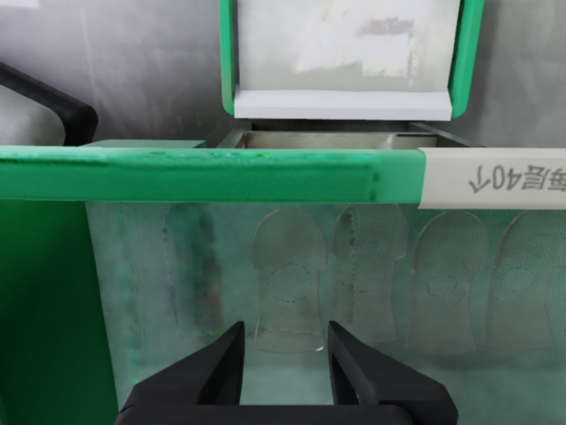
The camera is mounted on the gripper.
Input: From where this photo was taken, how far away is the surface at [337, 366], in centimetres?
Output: ~16.1 cm.
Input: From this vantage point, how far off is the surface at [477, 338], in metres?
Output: ~0.222 m.
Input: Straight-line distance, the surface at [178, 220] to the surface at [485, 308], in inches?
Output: ~6.7 in.
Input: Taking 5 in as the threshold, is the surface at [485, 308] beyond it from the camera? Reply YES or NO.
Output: YES.
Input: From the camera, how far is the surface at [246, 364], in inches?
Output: ~9.0 in.
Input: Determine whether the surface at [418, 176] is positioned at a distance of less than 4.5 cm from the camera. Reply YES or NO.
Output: NO.
